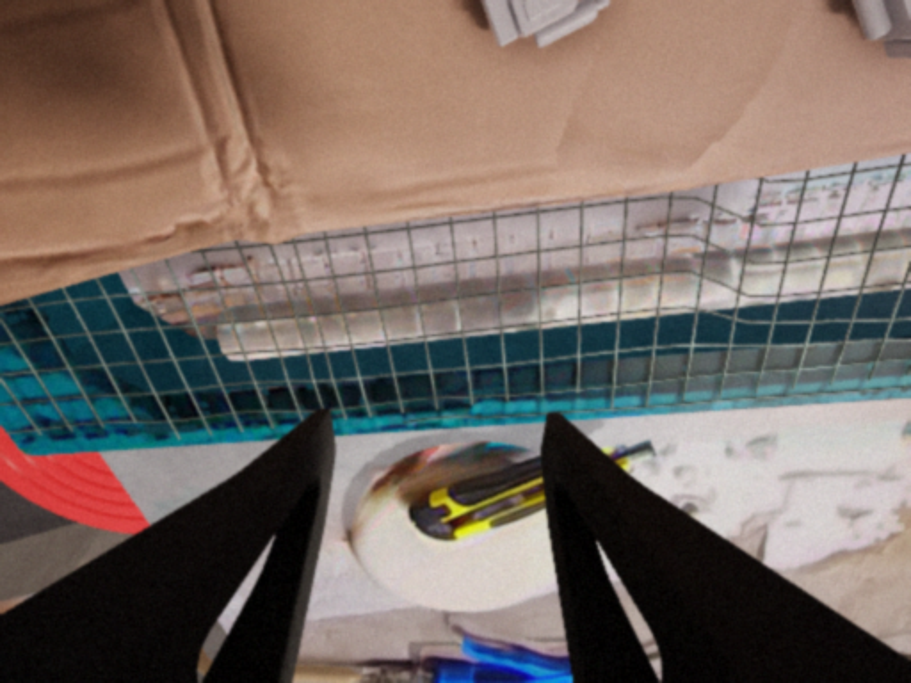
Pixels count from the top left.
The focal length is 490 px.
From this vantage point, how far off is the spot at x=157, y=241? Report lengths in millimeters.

182

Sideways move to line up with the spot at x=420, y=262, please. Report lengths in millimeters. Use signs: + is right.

-12

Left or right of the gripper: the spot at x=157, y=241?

left

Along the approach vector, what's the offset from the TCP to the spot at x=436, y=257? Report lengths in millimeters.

140

